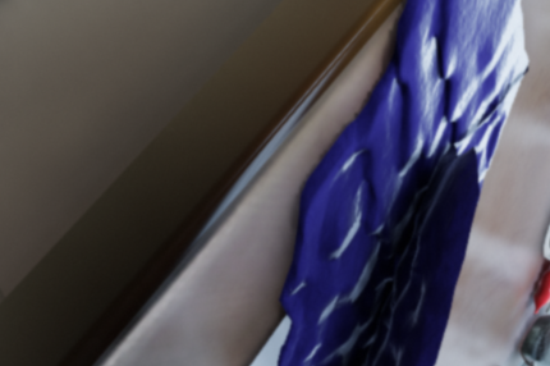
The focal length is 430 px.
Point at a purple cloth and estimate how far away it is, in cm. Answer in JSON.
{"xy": [354, 332], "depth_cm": 16.3}
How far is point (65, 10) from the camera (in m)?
0.44
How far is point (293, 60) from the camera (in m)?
0.12
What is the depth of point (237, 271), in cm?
11.5
